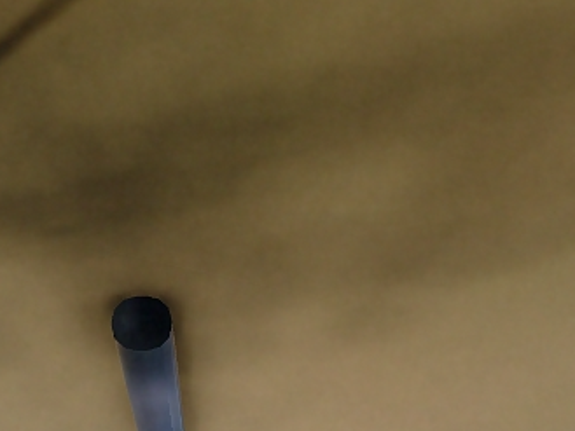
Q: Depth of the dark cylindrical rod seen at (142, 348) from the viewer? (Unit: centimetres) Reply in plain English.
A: The depth of the dark cylindrical rod seen at (142, 348) is 15.4 cm.
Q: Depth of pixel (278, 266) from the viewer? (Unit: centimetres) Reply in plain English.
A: The depth of pixel (278, 266) is 15.1 cm.
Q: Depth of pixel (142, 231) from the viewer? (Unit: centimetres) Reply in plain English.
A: The depth of pixel (142, 231) is 13.9 cm.
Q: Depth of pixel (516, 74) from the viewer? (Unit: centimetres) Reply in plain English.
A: The depth of pixel (516, 74) is 11.6 cm.
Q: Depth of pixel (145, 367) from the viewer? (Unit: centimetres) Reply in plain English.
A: The depth of pixel (145, 367) is 16.0 cm.
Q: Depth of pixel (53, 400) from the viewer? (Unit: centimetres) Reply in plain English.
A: The depth of pixel (53, 400) is 19.4 cm.
